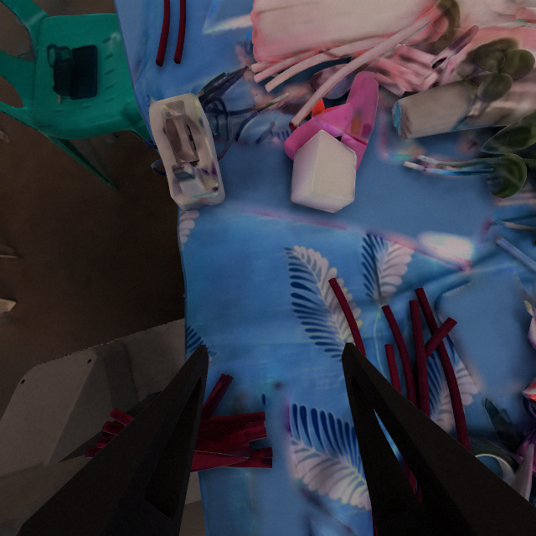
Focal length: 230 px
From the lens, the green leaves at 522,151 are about 23.1 cm away.
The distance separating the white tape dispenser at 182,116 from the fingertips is 22.7 cm.
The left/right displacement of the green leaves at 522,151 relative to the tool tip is 25.2 cm to the right.
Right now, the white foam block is 14.1 cm from the gripper tips.
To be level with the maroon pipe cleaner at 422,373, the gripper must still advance 3.8 cm.
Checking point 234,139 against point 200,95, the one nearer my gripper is point 234,139.
